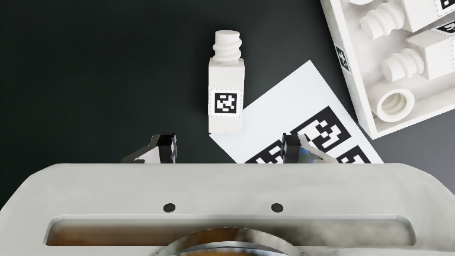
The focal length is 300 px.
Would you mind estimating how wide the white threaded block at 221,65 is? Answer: 1.2 inches
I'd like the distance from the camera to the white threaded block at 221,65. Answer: 9.7 inches
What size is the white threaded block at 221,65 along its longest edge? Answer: 3.5 inches
